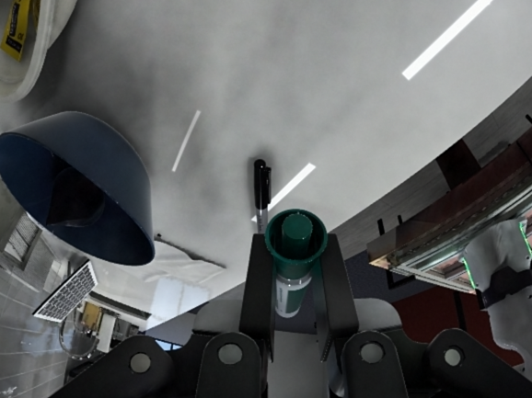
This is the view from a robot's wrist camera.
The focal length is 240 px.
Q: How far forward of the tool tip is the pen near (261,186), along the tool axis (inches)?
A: Around 4.0 inches to go.
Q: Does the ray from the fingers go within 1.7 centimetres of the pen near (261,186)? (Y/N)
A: N.
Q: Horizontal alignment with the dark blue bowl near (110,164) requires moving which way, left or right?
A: Going by the photo, left.
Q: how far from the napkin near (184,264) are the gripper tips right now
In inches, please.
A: Approximately 12.5 inches.
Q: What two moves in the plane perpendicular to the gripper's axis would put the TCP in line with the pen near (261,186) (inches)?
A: Move the gripper 0.8 inches left and 1.0 inches down.
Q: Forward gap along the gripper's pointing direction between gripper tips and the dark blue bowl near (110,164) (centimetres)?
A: It's 5.7 centimetres.
